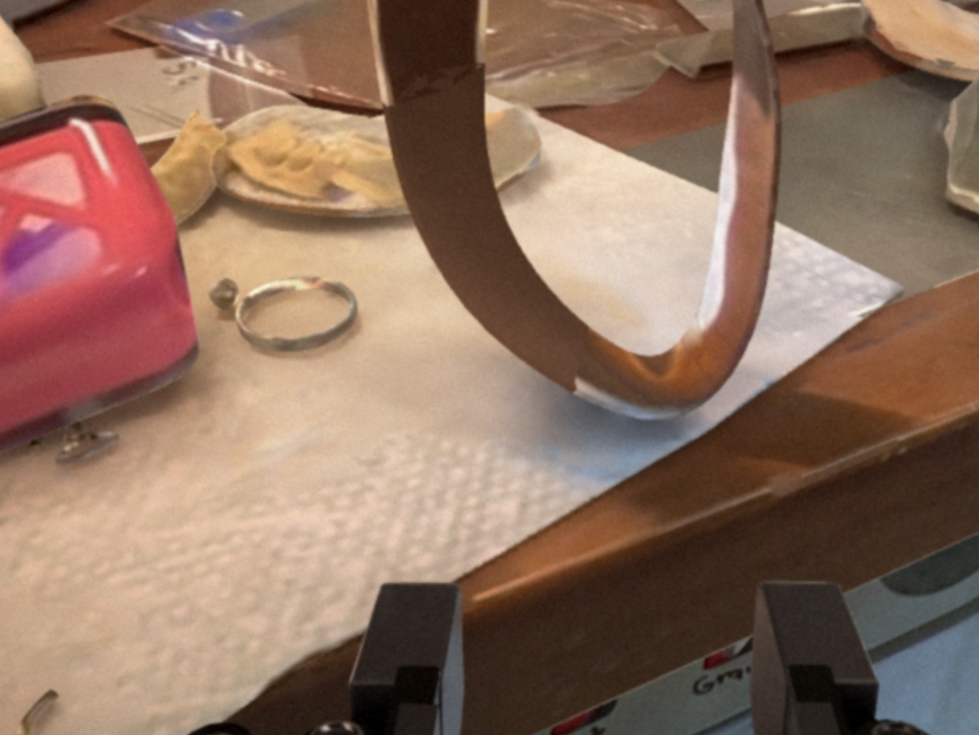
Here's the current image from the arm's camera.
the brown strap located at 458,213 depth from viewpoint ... 198 mm
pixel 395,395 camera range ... 214 mm
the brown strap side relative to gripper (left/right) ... left
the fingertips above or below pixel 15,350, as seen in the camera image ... below
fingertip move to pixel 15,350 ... 90 mm left; 8 mm up; 64 mm forward
